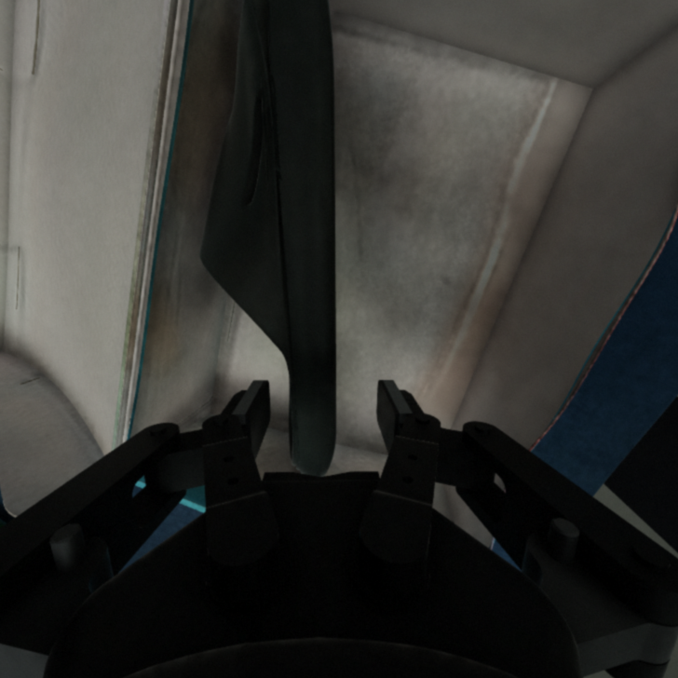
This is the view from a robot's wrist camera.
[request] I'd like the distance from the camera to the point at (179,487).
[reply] The camera sees the point at (179,487) at a depth of 102 mm.
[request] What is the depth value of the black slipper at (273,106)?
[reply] The black slipper at (273,106) appears at a camera distance of 112 mm.
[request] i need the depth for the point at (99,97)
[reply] The distance from the camera to the point at (99,97) is 156 mm.
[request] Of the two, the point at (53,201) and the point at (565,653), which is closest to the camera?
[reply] Checking the point at (53,201) against the point at (565,653), the one with less depth is the point at (565,653).
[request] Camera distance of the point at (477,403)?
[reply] Seen from the camera, the point at (477,403) lies at a depth of 216 mm.
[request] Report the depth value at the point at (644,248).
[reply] The point at (644,248) has a depth from the camera of 128 mm.
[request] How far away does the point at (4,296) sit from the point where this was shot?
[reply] From where the picture was taken, the point at (4,296) is about 247 mm away.
